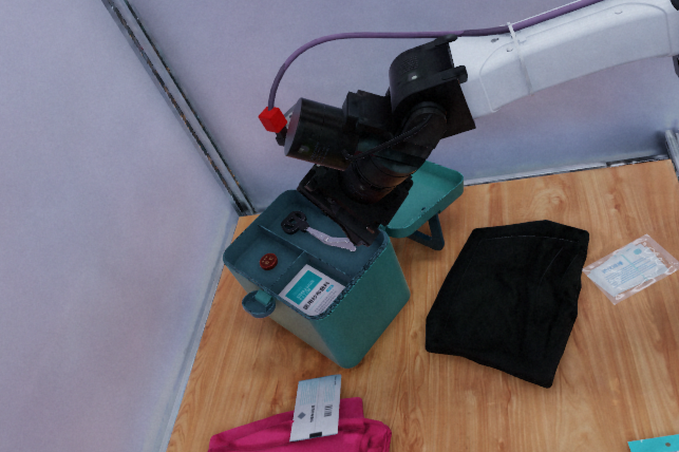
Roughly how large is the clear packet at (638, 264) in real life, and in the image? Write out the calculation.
Real span ≈ 10.1 cm
Opposite edges: (597, 287), (665, 250)
Span in pixels = sqrt((665 - 597)^2 + (287 - 250)^2) = 77 px
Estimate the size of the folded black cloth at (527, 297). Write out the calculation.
Real span ≈ 17.6 cm
Opposite edges: (447, 273), (577, 312)
Span in pixels = sqrt((577 - 447)^2 + (312 - 273)^2) = 136 px
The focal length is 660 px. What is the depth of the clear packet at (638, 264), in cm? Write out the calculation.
Depth = focal length * real span / span in pixels = 660 * 10.1 / 77 = 86.6 cm
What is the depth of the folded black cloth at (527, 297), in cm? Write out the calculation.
Depth = focal length * real span / span in pixels = 660 * 17.6 / 136 = 85.4 cm
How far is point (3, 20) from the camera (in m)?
0.787
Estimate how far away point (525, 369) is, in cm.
78.7
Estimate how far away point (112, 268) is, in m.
0.896
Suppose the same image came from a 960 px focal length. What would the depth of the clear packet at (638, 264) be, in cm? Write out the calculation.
Depth = focal length * real span / span in pixels = 960 * 10.1 / 77 = 125.9 cm
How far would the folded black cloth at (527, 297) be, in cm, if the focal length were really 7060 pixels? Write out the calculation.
Depth = focal length * real span / span in pixels = 7060 * 17.6 / 136 = 913.6 cm
